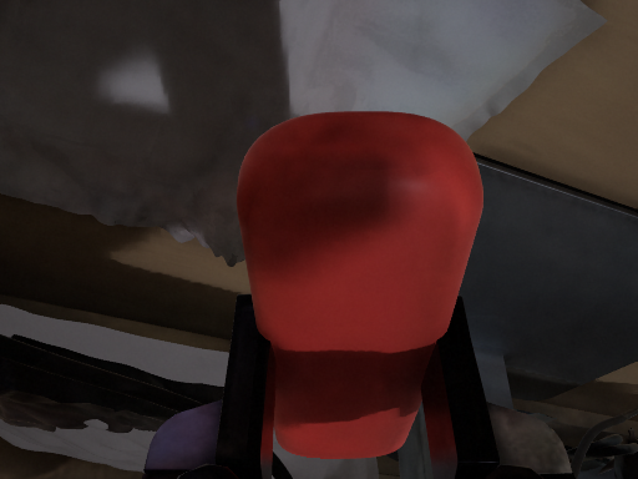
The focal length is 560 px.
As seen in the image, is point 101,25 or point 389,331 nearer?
point 389,331

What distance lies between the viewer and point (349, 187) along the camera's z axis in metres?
0.072

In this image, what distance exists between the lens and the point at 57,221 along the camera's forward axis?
25.2 cm

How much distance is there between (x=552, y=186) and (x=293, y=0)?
0.127 m

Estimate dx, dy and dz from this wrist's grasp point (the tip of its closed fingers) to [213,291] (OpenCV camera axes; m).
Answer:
(-0.063, 0.010, 0.181)

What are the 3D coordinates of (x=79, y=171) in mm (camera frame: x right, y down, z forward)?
(-95, -27, 221)

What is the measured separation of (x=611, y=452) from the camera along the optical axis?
1.338 ft

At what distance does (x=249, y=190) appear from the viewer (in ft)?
0.250

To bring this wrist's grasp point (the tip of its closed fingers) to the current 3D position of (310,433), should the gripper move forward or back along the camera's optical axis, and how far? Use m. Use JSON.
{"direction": "forward", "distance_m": 0.019}

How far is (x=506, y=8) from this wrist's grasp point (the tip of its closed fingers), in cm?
9.8

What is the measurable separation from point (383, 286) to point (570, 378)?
1.184ft

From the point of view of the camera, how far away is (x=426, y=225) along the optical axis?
0.250 ft

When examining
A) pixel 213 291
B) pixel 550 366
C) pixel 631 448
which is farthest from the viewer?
pixel 631 448

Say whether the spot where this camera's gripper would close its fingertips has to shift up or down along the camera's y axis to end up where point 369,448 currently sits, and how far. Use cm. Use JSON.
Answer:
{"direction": "down", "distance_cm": 3.9}

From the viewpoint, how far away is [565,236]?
25.0 centimetres

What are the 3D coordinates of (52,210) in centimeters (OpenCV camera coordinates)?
(-11.6, -1.3, 24.5)

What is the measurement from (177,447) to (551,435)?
6.3cm

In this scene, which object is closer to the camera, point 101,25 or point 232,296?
point 101,25

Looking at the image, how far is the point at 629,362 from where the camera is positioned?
370mm

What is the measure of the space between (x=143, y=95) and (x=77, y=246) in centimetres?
10.9

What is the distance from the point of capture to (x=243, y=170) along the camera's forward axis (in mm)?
79

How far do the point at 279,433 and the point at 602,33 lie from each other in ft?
0.503

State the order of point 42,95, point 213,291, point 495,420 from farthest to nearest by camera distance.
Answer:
point 213,291 → point 42,95 → point 495,420

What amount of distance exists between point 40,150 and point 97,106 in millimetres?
34

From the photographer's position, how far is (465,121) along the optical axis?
7.45 inches

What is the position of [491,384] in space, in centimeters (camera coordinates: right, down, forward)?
(10.4, 8.8, 33.8)
